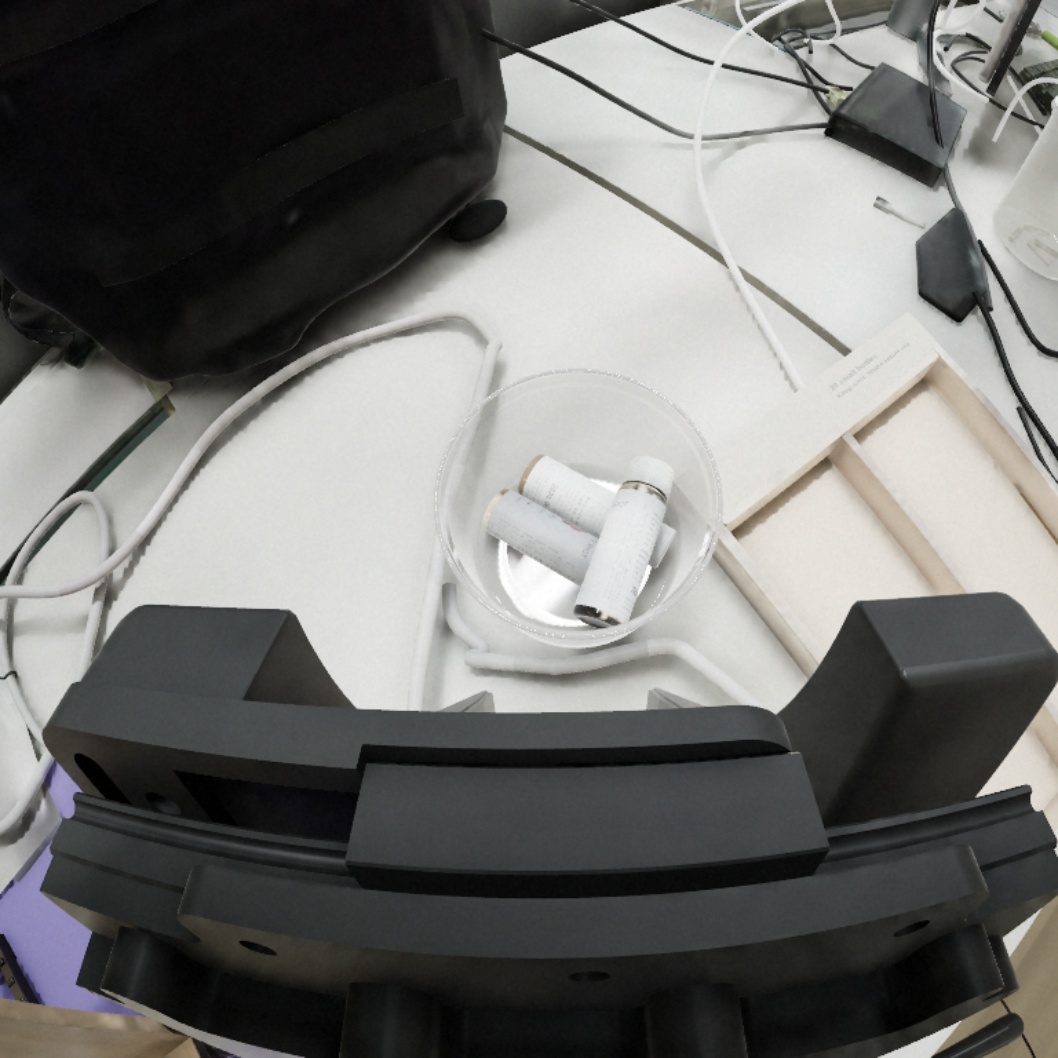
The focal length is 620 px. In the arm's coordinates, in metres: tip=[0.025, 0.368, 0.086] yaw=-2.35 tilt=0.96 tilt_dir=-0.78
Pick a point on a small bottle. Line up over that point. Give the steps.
Small bottle: pixel (550, 547)
Spot straight below the gripper: (570, 724)
Gap right in the picture: about -0.007 m
Gap up in the picture: about 0.080 m
Picture right, in the arm's axes = (cos(yaw), sin(yaw)) = (cos(-2.35), sin(-2.35)) = (-0.703, -0.711)
Picture up, in the arm's axes = (-sin(yaw), cos(yaw)) = (0.711, -0.703)
Move = gap right * picture right + gap up * picture up = -0.007 * (-0.703, -0.711) + 0.080 * (0.711, -0.703) = (0.062, -0.051) m
New position = tip + move = (0.025, 0.368) + (0.062, -0.051) = (0.087, 0.317) m
Distance to move = sqrt(0.062^2 + (-0.051)^2) = 0.080 m
Lined up to begin with (within 0.02 m)? 0.080 >= 0.02, so no
